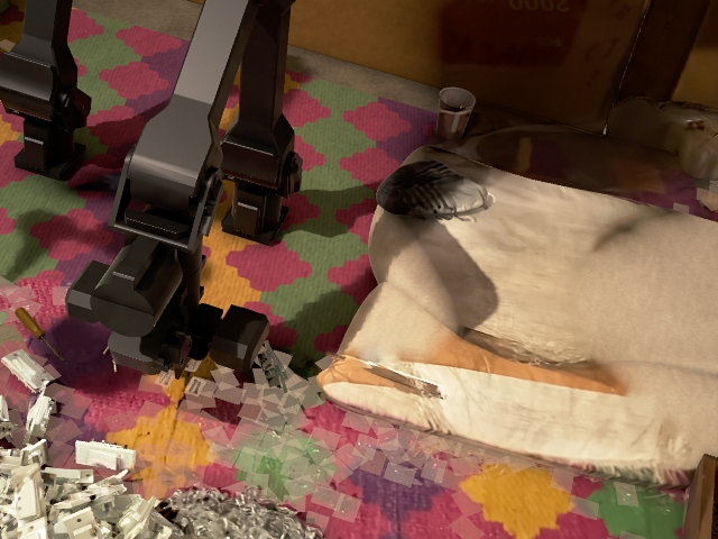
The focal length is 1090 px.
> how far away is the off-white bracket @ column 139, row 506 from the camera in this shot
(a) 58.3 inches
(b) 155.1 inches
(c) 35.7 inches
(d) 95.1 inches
c
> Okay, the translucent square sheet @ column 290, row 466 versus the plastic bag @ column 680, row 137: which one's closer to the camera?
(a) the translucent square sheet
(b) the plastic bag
a
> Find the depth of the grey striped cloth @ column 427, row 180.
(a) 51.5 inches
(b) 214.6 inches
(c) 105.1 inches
a
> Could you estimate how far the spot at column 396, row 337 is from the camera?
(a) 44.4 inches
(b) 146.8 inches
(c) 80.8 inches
a
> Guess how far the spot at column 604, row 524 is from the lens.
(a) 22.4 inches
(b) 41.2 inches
b
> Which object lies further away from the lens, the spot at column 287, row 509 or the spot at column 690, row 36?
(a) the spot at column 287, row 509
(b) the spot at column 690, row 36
b
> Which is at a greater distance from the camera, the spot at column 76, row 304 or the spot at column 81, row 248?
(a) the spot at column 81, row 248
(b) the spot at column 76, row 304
a
